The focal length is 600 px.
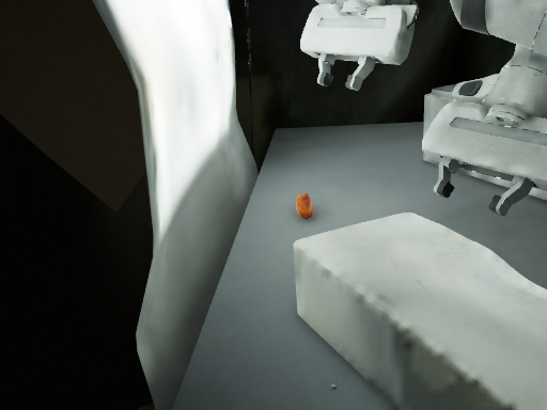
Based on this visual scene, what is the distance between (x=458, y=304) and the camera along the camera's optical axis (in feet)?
1.500

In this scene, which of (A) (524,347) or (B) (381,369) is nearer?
(A) (524,347)

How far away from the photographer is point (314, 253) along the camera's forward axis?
560mm

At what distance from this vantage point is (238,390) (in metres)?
0.509

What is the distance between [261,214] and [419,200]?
0.781 ft

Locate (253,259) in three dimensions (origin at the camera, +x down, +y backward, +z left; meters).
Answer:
(0.069, -0.744, 0.025)

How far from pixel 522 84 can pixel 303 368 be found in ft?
1.385

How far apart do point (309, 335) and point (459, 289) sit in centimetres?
16.3

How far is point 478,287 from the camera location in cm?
48.0

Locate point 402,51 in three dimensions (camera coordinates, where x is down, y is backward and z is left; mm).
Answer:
(-212, -825, -178)

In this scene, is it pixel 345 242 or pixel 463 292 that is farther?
pixel 345 242

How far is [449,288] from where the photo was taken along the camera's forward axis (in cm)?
48.1

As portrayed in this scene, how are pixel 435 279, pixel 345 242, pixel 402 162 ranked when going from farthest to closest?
pixel 402 162 → pixel 345 242 → pixel 435 279

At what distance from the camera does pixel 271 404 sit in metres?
0.489

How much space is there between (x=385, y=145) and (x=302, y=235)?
17.83 inches

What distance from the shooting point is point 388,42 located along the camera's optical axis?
82.2cm

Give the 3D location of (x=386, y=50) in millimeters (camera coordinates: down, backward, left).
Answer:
(-213, -822, -155)

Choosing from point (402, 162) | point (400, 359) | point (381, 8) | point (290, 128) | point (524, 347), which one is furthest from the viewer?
point (290, 128)

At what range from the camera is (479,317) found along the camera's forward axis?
1.440ft

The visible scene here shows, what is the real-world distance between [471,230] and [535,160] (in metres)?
0.147

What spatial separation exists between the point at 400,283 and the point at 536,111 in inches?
12.85

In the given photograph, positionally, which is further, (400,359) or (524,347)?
(400,359)

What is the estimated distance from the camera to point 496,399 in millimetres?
361
